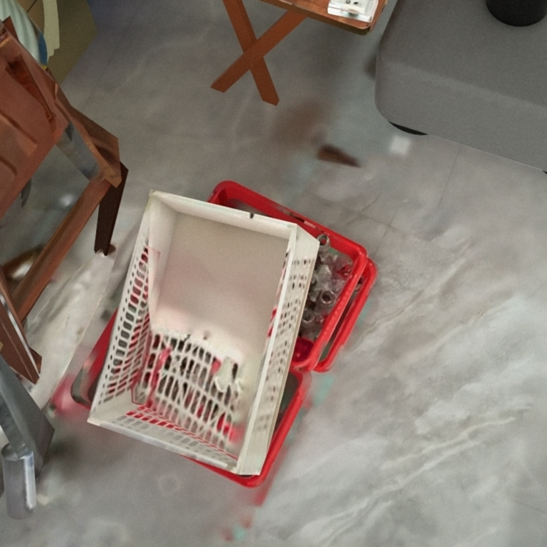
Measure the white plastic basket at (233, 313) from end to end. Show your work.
Real span ≈ 43.1 cm
Endpoints: (173, 452), (239, 210)
Apparent span = sqrt((239 - 173)^2 + (452 - 210)^2) = 251 px
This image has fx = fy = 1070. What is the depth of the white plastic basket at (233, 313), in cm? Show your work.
Depth = focal length * real span / apparent span = 1070 * 43.1 / 251 = 183.7 cm
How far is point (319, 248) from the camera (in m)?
2.040
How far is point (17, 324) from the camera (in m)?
1.846
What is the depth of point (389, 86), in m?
2.134
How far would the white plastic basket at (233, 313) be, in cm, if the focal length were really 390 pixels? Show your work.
Depth = focal length * real span / apparent span = 390 * 43.1 / 251 = 67.0 cm
